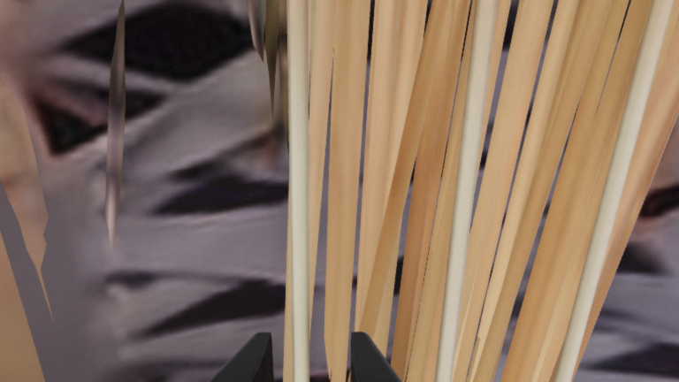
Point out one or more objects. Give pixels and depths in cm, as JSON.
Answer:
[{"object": "bare wooden skewer", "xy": [302, 299], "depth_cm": 14.0}]

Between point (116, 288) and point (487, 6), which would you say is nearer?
point (487, 6)

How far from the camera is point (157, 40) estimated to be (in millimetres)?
121

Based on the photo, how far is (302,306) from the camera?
0.461 ft

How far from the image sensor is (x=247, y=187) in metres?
0.137

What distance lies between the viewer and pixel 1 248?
12.9 centimetres

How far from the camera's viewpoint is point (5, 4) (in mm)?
113

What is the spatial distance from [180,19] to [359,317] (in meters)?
0.070

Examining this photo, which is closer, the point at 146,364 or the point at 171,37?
the point at 171,37

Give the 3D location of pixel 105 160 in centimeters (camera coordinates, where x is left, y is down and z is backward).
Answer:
(4.1, -0.5, -12.8)

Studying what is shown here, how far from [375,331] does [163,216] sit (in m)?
0.047

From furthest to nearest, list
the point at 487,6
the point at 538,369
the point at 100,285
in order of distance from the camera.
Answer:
the point at 538,369
the point at 100,285
the point at 487,6

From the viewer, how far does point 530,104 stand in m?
0.135

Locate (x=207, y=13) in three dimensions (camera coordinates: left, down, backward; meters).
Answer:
(0.022, -0.029, -0.121)

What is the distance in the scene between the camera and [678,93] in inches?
5.07

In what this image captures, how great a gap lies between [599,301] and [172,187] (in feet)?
0.290

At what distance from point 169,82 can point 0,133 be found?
28 mm

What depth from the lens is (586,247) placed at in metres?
0.144
